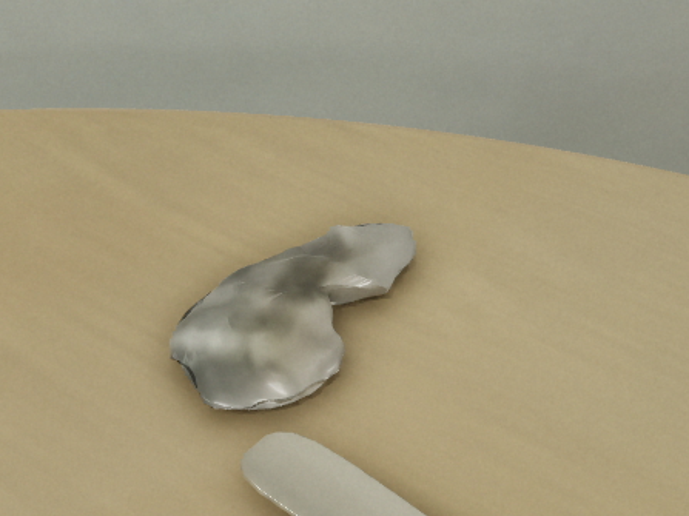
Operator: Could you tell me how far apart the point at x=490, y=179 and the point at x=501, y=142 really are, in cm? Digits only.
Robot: 2.1
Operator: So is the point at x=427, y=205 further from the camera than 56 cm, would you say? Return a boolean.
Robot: false
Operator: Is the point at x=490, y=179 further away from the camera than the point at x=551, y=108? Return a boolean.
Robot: false
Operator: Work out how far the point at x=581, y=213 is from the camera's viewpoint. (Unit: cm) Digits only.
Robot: 25.5
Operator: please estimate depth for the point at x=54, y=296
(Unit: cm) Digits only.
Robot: 22.2
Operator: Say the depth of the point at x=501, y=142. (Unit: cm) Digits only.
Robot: 28.1
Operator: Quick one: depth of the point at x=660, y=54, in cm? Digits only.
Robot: 60.7
